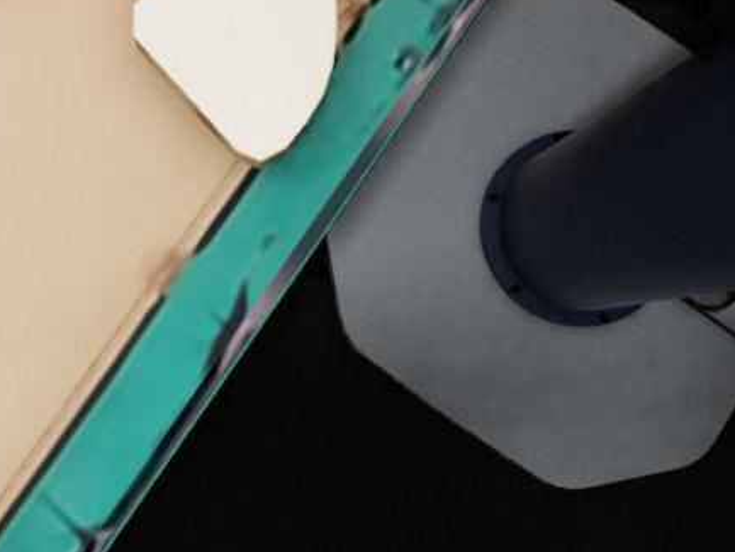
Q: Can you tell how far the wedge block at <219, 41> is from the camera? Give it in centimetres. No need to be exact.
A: About 20 cm.
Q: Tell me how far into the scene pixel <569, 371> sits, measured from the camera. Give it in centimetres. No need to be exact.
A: About 96 cm.
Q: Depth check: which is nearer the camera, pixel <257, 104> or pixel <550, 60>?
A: Pixel <257, 104>.
